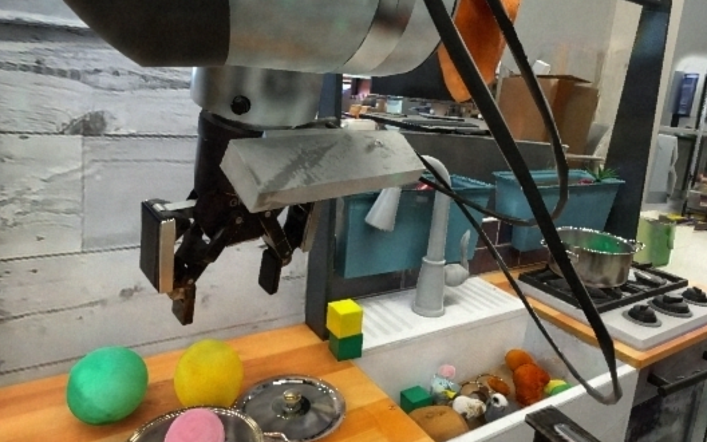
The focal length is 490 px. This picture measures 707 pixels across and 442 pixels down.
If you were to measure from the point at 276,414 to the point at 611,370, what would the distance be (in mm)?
349

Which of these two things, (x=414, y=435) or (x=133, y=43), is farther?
(x=414, y=435)

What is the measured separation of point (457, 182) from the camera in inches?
30.98

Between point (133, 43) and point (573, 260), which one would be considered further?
point (573, 260)

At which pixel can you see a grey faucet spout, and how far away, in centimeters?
[438,249], 65.6 centimeters

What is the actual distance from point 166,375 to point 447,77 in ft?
1.563

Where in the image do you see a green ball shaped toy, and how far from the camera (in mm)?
[123,378], 420 mm

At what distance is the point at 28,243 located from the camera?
17.82 inches

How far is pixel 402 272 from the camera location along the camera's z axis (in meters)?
0.736

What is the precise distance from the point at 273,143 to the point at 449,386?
0.465m

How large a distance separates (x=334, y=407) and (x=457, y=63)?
0.422 metres

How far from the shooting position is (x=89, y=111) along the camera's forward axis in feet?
1.466

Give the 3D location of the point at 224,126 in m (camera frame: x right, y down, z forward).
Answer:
(-0.084, -0.062, 0.320)

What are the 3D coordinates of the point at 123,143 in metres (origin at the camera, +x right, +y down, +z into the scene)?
(-0.216, -0.074, 0.469)

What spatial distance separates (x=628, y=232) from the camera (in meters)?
0.930

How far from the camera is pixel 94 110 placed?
17.67 inches

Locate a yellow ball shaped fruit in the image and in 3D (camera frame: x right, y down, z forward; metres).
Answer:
[201,382], at (-0.125, 0.132, 0.425)

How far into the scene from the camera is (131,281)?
0.508 metres

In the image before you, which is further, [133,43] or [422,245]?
[422,245]

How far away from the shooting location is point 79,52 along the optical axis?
431 mm
